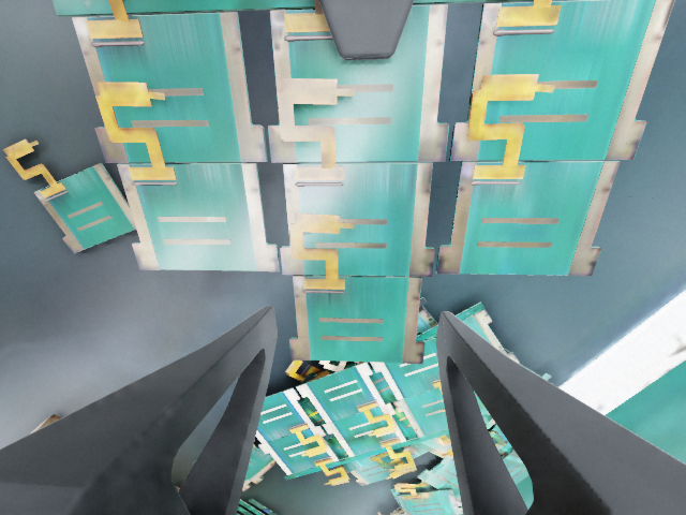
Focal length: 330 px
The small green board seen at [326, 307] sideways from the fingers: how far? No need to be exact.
left 0.01 m
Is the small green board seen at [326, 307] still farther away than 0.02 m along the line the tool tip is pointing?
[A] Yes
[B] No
B
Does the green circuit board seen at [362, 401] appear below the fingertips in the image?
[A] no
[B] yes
B
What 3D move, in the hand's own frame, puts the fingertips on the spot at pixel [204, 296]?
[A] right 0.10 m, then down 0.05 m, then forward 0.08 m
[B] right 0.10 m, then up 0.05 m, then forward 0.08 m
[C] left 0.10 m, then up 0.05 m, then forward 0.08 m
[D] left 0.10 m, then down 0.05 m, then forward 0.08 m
D
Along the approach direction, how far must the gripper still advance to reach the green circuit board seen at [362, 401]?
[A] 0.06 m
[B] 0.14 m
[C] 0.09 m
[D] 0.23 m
A
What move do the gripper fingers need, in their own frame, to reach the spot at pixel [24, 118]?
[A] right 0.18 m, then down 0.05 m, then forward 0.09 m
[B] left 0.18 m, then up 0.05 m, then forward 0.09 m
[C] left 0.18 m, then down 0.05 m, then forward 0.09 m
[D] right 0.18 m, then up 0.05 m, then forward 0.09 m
B
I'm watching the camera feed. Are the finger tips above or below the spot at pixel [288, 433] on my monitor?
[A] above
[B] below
A
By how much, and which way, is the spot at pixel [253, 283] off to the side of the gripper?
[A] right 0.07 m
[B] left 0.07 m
B
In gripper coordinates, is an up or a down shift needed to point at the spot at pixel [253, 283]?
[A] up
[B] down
B
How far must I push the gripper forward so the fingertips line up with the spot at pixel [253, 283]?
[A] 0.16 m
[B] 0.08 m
B
